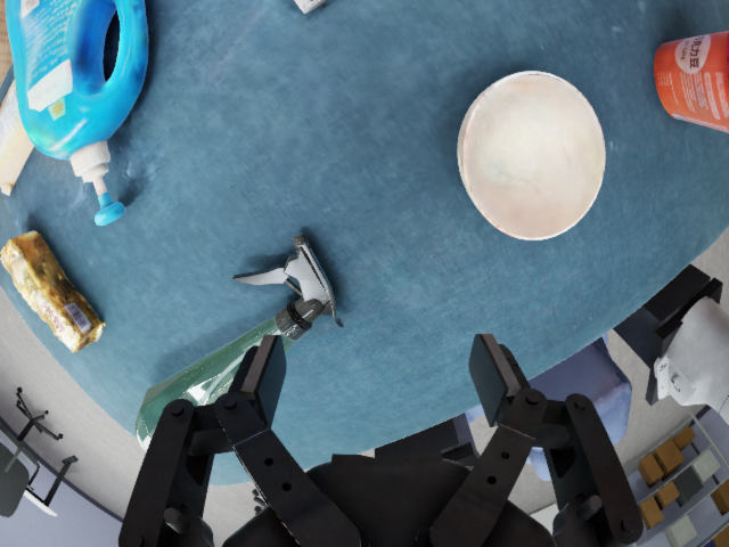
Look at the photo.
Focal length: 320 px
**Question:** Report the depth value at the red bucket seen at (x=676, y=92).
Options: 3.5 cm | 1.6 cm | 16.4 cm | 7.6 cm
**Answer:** 16.4 cm

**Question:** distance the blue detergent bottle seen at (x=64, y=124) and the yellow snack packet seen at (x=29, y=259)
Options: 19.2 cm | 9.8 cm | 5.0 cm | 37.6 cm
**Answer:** 19.2 cm

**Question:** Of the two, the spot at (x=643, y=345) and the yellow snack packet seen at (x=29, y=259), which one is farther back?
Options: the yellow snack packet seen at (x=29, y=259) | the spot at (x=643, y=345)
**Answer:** the spot at (x=643, y=345)

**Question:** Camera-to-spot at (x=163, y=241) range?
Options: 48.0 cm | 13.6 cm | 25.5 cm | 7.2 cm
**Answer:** 25.5 cm

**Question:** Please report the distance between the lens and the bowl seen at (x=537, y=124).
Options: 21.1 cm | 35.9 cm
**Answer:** 21.1 cm

